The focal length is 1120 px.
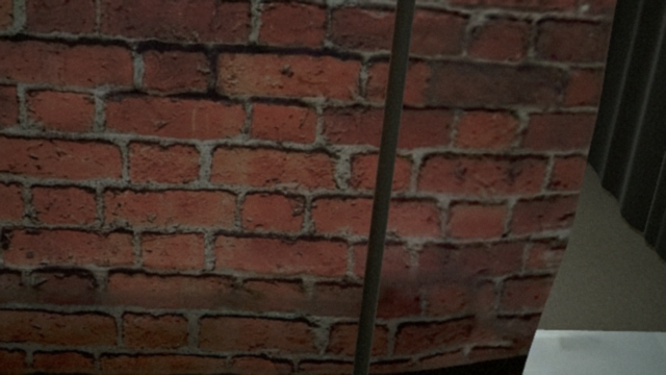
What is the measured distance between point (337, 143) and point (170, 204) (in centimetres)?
24.9

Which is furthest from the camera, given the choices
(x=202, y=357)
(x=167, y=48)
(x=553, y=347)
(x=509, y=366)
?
(x=553, y=347)

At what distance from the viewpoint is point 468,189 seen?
160.9cm

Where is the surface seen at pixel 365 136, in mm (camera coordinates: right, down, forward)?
(45, -70, 1548)

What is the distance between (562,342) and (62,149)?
5.437ft

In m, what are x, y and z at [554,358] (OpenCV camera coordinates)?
(0.540, 0.418, 2.727)

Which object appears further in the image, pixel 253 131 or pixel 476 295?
pixel 476 295

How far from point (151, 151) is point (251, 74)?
174 mm

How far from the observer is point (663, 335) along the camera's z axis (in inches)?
112.57

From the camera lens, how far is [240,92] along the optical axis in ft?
4.892

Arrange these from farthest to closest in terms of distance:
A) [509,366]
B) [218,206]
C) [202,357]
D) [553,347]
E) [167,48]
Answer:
[553,347], [509,366], [202,357], [218,206], [167,48]

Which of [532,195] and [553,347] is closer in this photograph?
[532,195]

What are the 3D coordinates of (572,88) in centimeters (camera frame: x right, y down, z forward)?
(33.8, -14.0, 157.2)

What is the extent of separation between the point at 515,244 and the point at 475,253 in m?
0.069

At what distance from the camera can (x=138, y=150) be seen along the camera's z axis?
1.512 meters

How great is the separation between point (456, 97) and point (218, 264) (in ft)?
1.369

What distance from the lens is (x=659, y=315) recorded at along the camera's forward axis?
3.298m

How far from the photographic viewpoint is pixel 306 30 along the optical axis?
57.76 inches

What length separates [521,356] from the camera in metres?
1.806

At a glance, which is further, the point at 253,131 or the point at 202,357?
the point at 202,357

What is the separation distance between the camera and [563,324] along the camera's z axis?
3208mm

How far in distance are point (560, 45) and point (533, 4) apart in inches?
3.10

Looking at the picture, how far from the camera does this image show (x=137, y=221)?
61.49 inches
